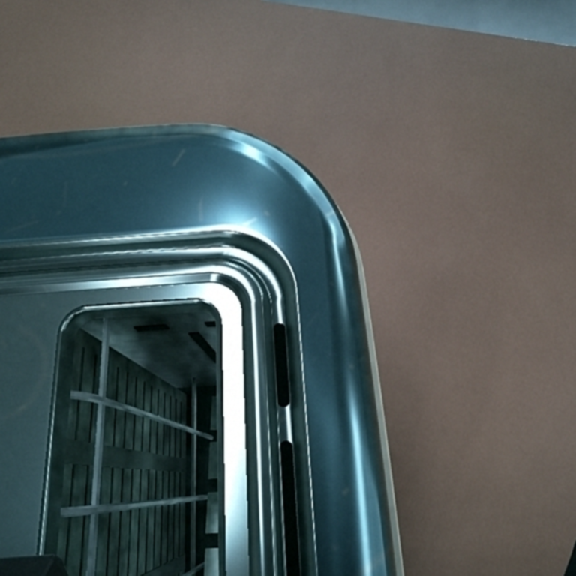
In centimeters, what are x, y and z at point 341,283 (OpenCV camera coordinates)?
(1.2, -0.1, 12.5)

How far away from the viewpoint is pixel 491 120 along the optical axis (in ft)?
1.338

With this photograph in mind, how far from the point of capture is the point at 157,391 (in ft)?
0.714

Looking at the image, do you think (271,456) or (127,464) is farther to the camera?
(127,464)

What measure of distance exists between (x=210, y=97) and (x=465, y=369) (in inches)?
11.07

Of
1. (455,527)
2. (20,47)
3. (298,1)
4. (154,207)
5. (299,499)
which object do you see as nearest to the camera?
(299,499)

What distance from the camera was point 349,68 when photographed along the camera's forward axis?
0.435 metres

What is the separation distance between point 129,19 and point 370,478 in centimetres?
47.4

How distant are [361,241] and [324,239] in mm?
247

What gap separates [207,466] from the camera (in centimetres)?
25.5

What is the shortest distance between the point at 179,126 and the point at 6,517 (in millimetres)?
100

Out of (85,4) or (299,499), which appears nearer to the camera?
(299,499)

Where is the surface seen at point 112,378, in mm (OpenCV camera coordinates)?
(-56, 29, 171)

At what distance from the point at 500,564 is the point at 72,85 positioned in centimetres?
45.2

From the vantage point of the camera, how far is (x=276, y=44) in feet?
1.471

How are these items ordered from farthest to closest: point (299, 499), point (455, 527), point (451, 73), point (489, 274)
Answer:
point (451, 73), point (489, 274), point (455, 527), point (299, 499)

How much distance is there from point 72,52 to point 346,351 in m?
0.441

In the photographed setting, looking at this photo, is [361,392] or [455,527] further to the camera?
[455,527]

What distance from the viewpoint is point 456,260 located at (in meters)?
0.362

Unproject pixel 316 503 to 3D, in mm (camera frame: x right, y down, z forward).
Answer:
(6, 42, 106)

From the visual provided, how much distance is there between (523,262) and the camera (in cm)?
35.9

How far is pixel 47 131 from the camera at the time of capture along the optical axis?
42.1 cm

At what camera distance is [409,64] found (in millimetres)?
434
